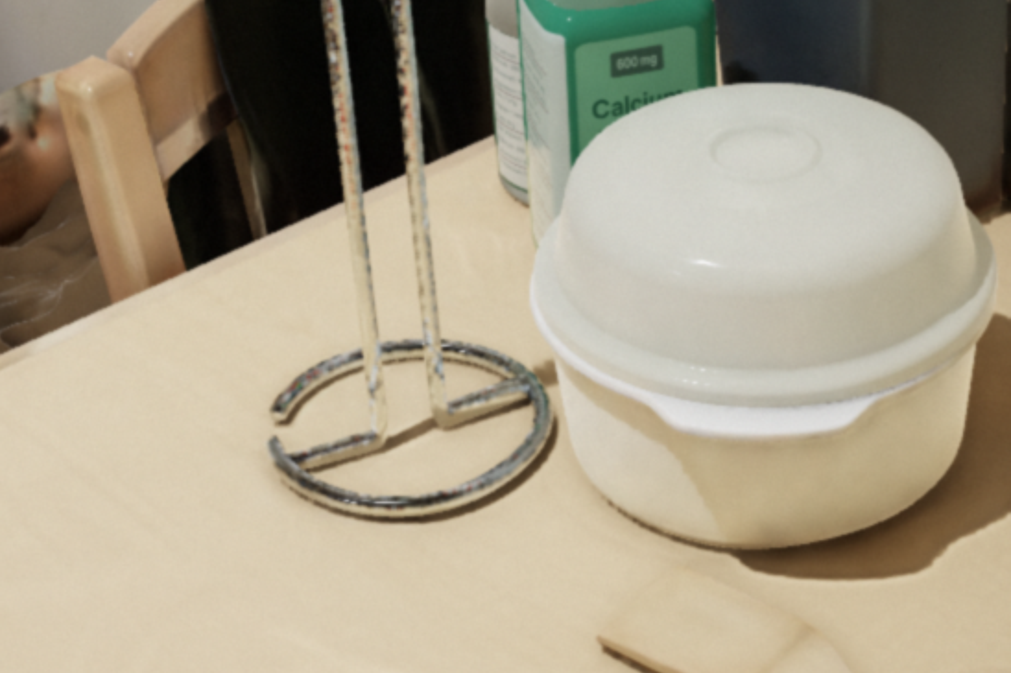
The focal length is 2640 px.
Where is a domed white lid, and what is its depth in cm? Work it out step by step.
Position in the image: (825, 192)
Edges: (538, 245), (992, 245)
Size in pixels = 992 - 538 = 454 px
Physical size ≈ 20.2 cm
Depth = focal length * physical size / size in pixels = 2640 * 20.2 / 454 = 117.5 cm
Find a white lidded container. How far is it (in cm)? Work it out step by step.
Position in the image: (838, 445)
Edges: (564, 407), (962, 428)
Size in pixels = sqrt((962 - 564)^2 + (428 - 407)^2) = 399 px
Physical size ≈ 17.5 cm
Depth = focal length * physical size / size in pixels = 2640 * 17.5 / 399 = 115.8 cm
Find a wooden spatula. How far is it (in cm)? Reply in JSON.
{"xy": [738, 649], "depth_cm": 108.8}
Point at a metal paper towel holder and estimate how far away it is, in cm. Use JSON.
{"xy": [436, 378], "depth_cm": 123.2}
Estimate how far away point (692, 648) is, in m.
1.092
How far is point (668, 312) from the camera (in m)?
1.107
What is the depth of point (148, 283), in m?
1.413
